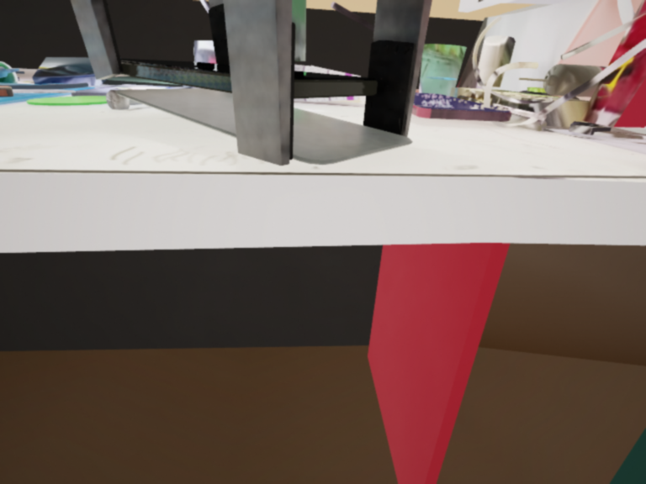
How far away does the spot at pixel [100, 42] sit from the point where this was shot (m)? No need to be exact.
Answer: 0.19 metres
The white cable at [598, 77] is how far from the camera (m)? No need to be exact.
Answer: 0.24 metres
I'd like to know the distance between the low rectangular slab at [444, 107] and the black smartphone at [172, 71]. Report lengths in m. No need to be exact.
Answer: 0.20 metres
